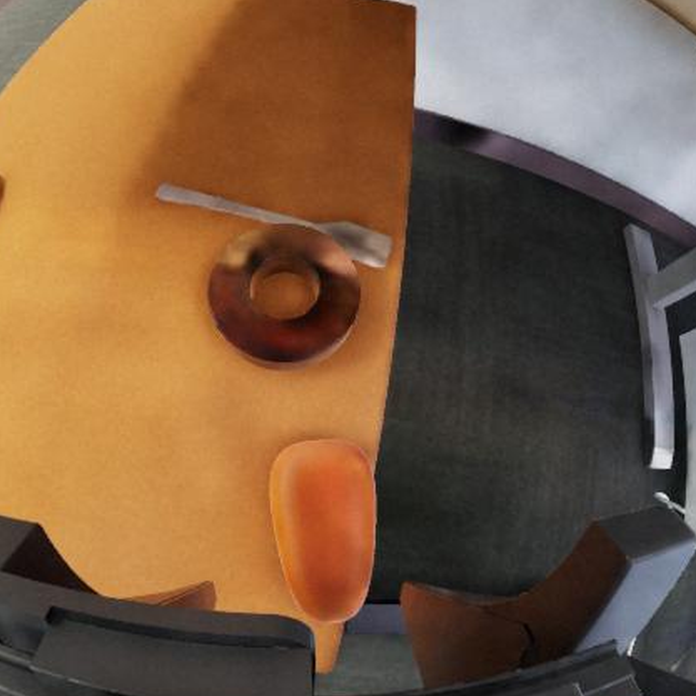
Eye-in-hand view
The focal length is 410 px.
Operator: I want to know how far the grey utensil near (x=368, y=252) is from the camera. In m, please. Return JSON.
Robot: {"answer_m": 0.231}
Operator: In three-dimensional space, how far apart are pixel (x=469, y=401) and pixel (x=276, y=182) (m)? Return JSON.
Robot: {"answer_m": 0.671}
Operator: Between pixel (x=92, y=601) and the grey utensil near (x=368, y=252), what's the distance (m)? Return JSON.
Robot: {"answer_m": 0.218}
